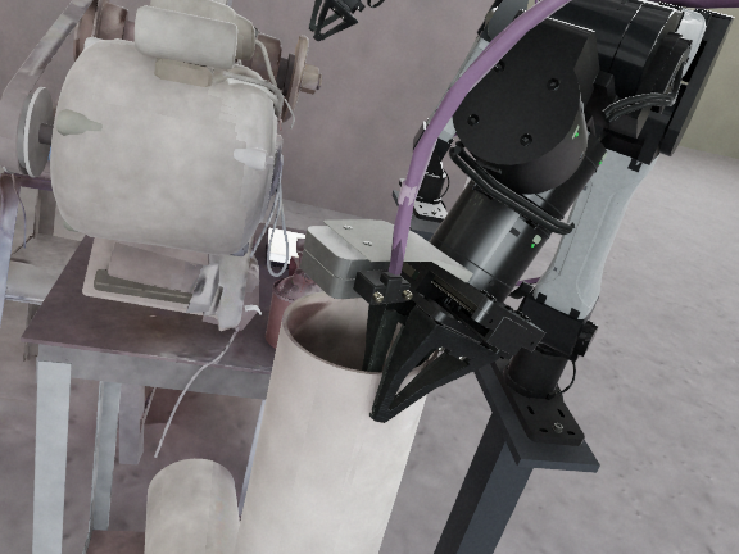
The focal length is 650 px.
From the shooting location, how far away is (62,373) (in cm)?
74.8

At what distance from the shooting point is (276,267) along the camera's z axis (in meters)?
1.064

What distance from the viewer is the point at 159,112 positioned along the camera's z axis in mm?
571

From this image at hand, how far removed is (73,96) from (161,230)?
13.6 cm

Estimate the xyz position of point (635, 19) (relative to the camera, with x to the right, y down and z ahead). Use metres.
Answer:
(0.140, -0.136, 0.344)

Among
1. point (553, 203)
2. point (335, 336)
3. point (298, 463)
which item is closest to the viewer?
point (553, 203)

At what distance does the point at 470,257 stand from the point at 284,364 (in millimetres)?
140

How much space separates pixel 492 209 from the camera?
1.181ft

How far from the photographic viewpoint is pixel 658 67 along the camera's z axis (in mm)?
346

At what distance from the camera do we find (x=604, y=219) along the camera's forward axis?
642 millimetres

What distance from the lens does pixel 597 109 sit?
362mm

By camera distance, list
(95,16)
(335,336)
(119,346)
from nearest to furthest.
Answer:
(335,336) < (119,346) < (95,16)

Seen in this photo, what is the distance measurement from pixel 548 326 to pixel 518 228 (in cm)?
40.2

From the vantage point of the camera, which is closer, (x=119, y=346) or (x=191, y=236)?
(x=191, y=236)

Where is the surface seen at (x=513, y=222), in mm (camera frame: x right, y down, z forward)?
(79, -30, 358)

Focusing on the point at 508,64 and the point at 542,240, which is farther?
the point at 542,240

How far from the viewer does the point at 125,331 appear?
2.541 ft

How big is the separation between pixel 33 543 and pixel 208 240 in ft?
1.699

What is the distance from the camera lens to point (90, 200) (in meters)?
0.582

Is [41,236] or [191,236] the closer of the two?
[191,236]

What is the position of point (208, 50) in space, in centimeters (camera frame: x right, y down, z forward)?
(-13.8, -19.4, 56.1)

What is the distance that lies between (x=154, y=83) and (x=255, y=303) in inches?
12.39

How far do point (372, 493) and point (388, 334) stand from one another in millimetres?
117
